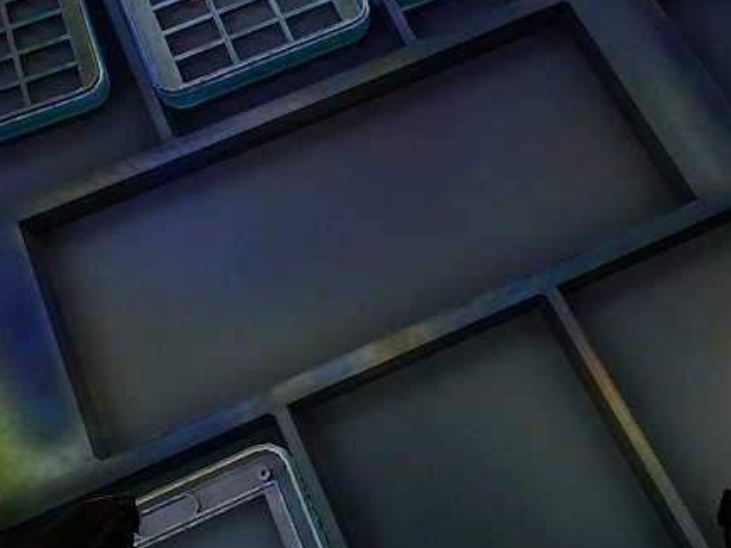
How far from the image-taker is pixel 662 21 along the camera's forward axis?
199 millimetres

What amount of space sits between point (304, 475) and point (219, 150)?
7.9cm

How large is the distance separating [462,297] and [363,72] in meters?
0.06

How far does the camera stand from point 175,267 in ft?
0.64

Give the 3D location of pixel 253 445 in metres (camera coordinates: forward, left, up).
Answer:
(0.179, 0.023, -0.036)

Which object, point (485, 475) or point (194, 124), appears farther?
point (194, 124)

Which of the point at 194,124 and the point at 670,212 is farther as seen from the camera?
the point at 194,124

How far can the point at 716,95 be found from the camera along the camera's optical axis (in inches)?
7.51

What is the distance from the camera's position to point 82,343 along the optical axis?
191 millimetres

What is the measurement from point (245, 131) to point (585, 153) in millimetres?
80

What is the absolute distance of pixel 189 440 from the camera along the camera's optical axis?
17.3cm

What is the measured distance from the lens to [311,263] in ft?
0.63

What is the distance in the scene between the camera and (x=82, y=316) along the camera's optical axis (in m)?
0.19

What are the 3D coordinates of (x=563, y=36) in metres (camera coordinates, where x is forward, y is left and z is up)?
(0.209, -0.049, 0.059)

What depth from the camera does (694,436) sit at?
17.2 cm

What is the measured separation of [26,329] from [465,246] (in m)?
0.10

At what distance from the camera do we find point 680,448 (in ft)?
0.56

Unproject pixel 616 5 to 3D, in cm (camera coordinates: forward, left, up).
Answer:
(20.2, -6.0, 6.4)

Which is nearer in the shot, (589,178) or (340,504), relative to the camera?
(340,504)

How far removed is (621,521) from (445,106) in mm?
103

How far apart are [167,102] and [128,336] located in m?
0.06
